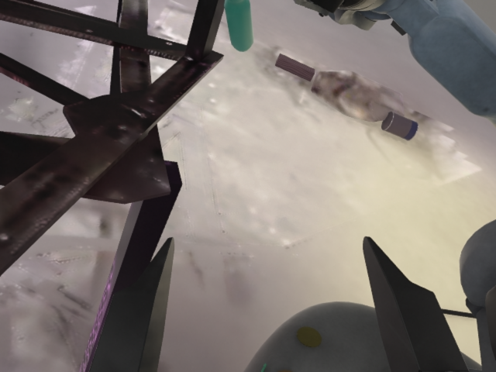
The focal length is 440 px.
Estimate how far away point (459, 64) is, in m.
0.527
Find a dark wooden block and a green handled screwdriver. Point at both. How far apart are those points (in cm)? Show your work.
Dark wooden block: at (293, 66), depth ≈ 191.7 cm
Green handled screwdriver: at (242, 28), depth ≈ 38.3 cm
Offset across the image ≈ 43.9 cm
Depth offset = 191.7 - 38.3 = 153.4 cm
Total distance = √(offset across the image² + depth offset²) = √(43.9² + 153.4²) = 159.6 cm
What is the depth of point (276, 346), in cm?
64.6
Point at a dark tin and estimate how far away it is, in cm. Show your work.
Position in the image: (400, 122)
Edge pixels: (384, 119), (416, 133)
Span in the image = √((416 - 384)² + (133 - 119)²) = 35 px
True span ≈ 14.4 cm
Depth = focal length × true span / span in the image = 440 × 14.4 / 35 = 181.0 cm
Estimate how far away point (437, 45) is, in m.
0.519
